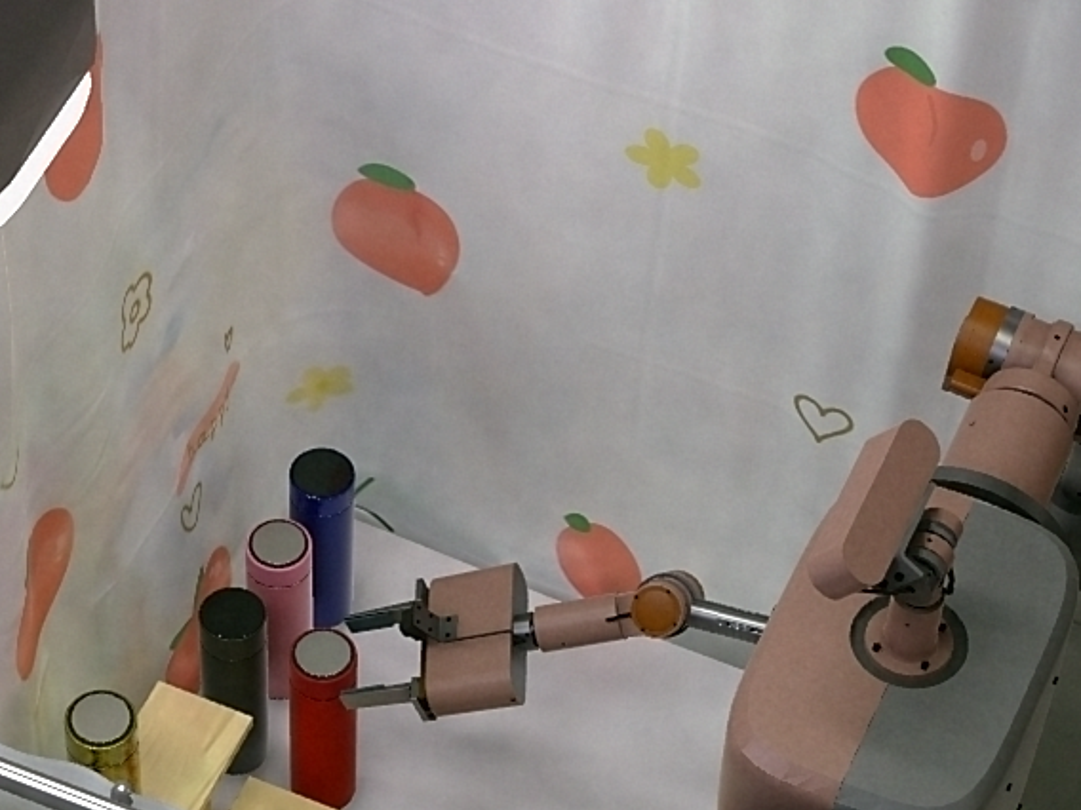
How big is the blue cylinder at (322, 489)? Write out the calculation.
Actual size ≈ 7.0 cm
Edges: (322, 446), (322, 517)
Size in pixels = 517 − 446 = 71 px
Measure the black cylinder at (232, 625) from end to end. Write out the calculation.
Actual size ≈ 7.1 cm
Edges: (232, 587), (232, 661)
Size in pixels = 661 − 587 = 74 px
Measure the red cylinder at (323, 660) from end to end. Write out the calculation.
Actual size ≈ 6.9 cm
Edges: (323, 627), (323, 701)
Size in pixels = 701 − 627 = 74 px
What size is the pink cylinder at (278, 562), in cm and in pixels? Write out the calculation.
Actual size ≈ 6.7 cm
Edges: (278, 519), (278, 587)
Size in pixels = 587 − 519 = 68 px
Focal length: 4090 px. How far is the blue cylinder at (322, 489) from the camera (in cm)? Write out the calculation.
Distance = focal length × actual size ÷ size in pixels = 4090 × 7.0 ÷ 71 = 403.2 cm
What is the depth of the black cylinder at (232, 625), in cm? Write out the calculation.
Distance = focal length × actual size ÷ size in pixels = 4090 × 7.1 ÷ 74 = 392.4 cm
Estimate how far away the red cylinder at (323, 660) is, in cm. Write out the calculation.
Distance = focal length × actual size ÷ size in pixels = 4090 × 6.9 ÷ 74 = 381.4 cm
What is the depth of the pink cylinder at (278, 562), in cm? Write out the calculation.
Distance = focal length × actual size ÷ size in pixels = 4090 × 6.7 ÷ 68 = 403.0 cm
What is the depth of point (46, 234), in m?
3.289
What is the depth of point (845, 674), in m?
3.120
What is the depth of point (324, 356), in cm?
400.7
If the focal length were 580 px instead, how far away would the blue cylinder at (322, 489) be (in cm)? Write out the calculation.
Distance = focal length × actual size ÷ size in pixels = 580 × 7.0 ÷ 71 = 57.2 cm
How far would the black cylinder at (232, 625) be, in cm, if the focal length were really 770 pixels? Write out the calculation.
Distance = focal length × actual size ÷ size in pixels = 770 × 7.1 ÷ 74 = 73.9 cm
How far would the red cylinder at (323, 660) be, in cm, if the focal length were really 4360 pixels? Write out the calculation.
Distance = focal length × actual size ÷ size in pixels = 4360 × 6.9 ÷ 74 = 406.5 cm
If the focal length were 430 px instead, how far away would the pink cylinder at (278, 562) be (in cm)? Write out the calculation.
Distance = focal length × actual size ÷ size in pixels = 430 × 6.7 ÷ 68 = 42.4 cm
